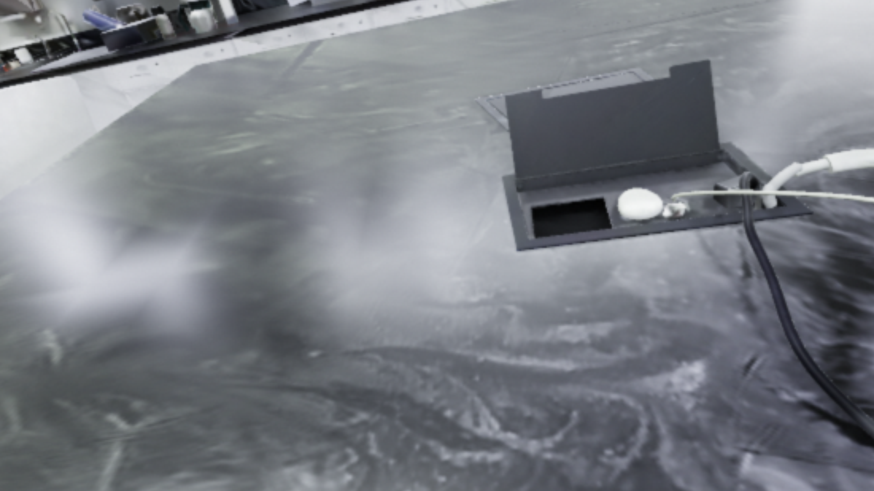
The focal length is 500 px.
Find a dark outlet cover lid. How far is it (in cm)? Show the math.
Location: (539, 146)
Endpoints: (510, 133), (714, 104)
Span in pixels = √((714 − 510)² + (133 − 104)²) = 206 px
Real span ≈ 19.6 cm
Depth = focal length × real span / span in pixels = 500 × 19.6 / 206 = 47.6 cm
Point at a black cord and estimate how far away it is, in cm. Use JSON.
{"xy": [796, 342], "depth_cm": 27.3}
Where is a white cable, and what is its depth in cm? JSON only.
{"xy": [838, 162], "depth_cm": 37.0}
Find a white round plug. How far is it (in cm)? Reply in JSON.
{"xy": [649, 204], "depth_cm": 43.5}
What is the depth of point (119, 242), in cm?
58.4
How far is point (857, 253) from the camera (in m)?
0.341
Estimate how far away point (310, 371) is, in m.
0.353
